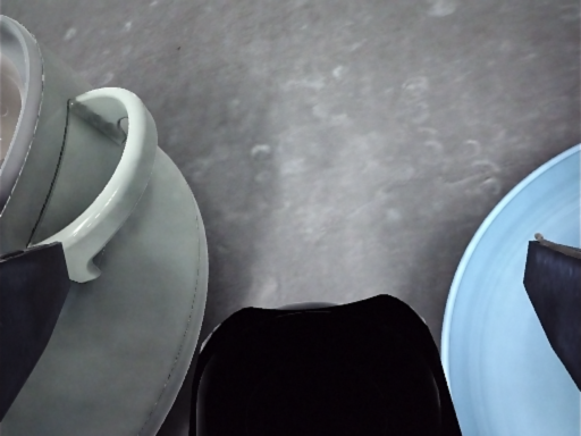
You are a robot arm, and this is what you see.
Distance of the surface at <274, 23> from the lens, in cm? 37.2 cm.
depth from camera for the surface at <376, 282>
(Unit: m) 0.236 m.
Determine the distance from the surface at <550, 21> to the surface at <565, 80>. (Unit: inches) 1.8 in.
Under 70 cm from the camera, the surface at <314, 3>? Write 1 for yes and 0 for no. 1
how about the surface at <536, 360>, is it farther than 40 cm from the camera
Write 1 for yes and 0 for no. 0
